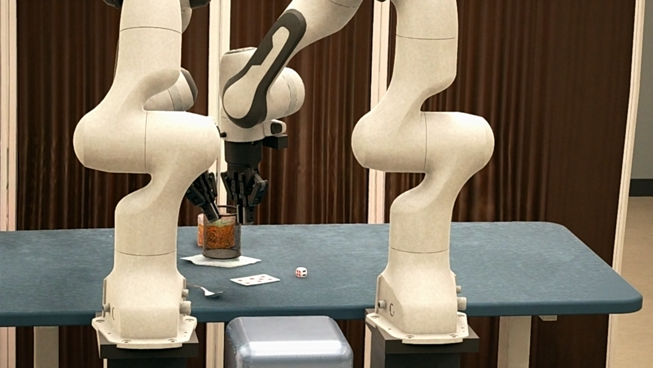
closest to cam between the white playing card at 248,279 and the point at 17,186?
the white playing card at 248,279

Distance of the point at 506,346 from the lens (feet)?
13.0 ft

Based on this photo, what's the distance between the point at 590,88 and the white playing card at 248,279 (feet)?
3.7 ft

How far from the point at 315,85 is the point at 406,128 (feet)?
4.0 ft

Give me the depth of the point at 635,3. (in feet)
14.3 ft

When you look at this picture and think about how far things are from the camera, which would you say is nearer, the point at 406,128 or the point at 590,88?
the point at 406,128

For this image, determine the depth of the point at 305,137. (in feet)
14.8 ft

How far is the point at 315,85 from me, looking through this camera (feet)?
14.8 ft

